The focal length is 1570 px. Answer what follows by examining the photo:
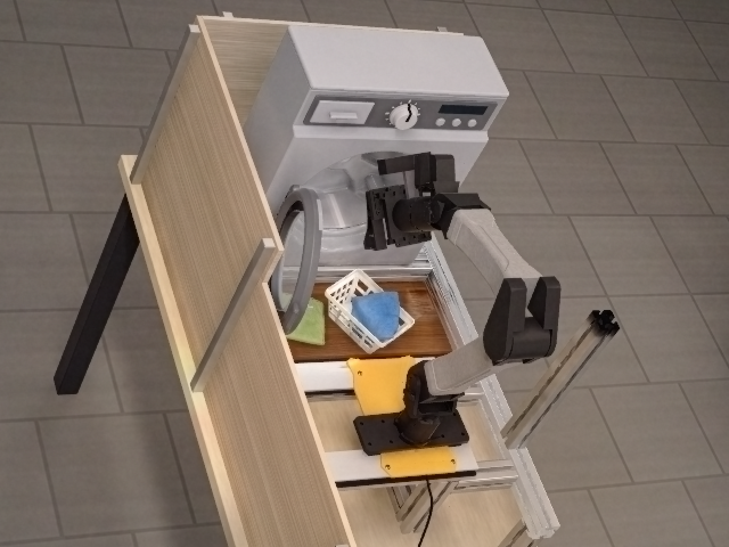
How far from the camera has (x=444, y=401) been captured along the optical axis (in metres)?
2.577

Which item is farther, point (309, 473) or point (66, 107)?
point (66, 107)

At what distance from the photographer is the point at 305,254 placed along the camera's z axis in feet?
8.168

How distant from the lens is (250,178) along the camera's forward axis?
261.2 cm

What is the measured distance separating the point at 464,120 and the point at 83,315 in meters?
1.122

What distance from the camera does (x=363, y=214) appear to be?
2.880m

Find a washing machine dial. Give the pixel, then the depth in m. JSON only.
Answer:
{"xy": [399, 115], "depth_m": 2.595}

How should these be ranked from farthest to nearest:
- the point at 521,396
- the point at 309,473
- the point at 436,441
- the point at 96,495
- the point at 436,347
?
the point at 521,396 > the point at 96,495 > the point at 436,347 > the point at 436,441 > the point at 309,473

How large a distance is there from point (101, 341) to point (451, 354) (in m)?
1.494

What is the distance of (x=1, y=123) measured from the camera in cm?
406.5

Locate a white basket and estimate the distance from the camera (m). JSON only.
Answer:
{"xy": [343, 321], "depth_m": 2.856}

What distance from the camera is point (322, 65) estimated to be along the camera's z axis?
8.313ft

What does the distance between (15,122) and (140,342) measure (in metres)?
0.736

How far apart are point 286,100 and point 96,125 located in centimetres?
171.4

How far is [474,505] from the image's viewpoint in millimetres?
2873

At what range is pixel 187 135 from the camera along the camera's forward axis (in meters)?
2.856

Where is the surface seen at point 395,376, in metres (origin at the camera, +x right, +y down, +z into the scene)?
(0.054, 0.176, 2.690)

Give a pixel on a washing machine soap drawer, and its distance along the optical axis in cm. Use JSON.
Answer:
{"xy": [357, 108], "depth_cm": 256.3}

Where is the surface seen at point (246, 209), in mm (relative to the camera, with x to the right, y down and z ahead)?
(-197, -108, 2626)

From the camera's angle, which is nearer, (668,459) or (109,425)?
(109,425)
